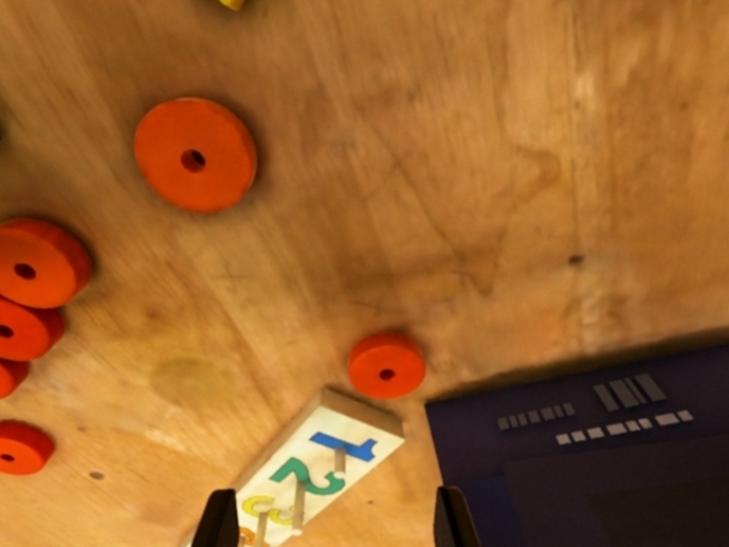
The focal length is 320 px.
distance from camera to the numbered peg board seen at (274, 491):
21.7 centimeters.
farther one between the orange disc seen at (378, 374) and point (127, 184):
The orange disc seen at (378, 374).
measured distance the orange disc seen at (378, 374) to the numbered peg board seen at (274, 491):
11.5 centimeters.
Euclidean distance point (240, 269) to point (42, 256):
7.1 centimeters.
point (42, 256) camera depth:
11.4 centimeters.
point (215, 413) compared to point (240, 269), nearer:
Point (240, 269).
